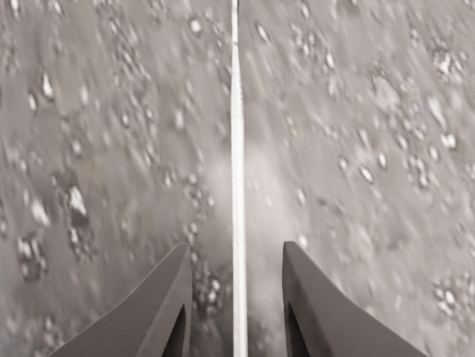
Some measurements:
Getting the TCP in line with the surface at (231, 94) takes zero centimetres to the left and three centimetres up.
Along the gripper's pointing direction, the surface at (237, 241) lies ahead of the fingertips by two centimetres.
The surface at (231, 94) lies ahead of the gripper tips, along the gripper axis, by five centimetres.
Looking down the gripper's axis, the fingertips are behind the surface at (240, 199) by three centimetres.
